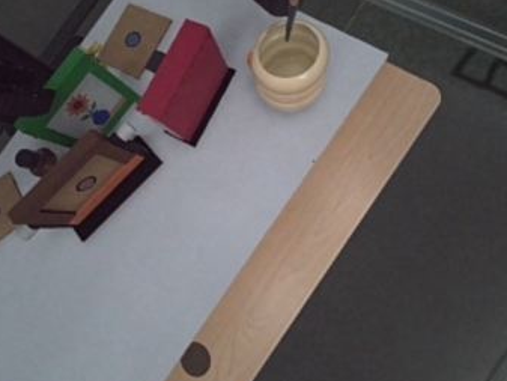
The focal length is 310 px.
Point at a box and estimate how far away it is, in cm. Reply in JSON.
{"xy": [182, 97], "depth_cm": 42.4}
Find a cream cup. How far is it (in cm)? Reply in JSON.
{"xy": [304, 79], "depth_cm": 38.5}
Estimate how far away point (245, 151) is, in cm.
48.5
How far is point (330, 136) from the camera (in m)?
0.460
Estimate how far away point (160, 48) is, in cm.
55.7
